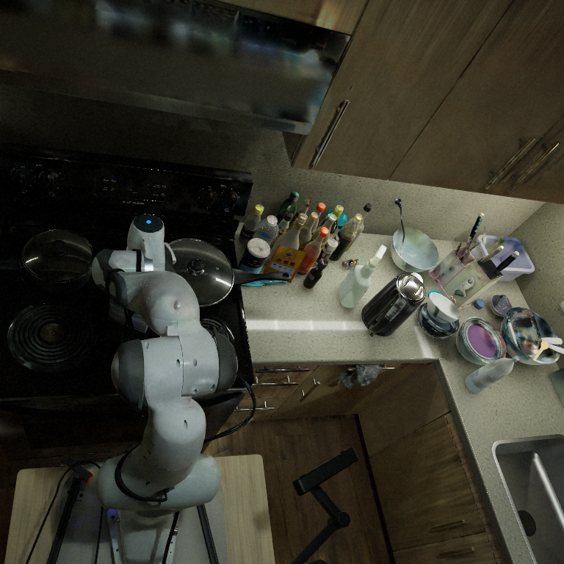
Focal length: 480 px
Determine whether the door seen at (443, 497) is positioned at a distance of less than 400 cm from the camera. Write 1 for yes and 0 for no.
=> 1
Which one is more in the foreground, the glass lid seen at (62, 246) or the spray bottle seen at (362, 283)?
=> the glass lid
How far does the point at (407, 159) lie from the point of view of this shot?
=> approximately 136 cm
the point at (443, 217) further from lens than the electric kettle seen at (376, 315)
Write 1 for yes and 0 for no.
=> 1
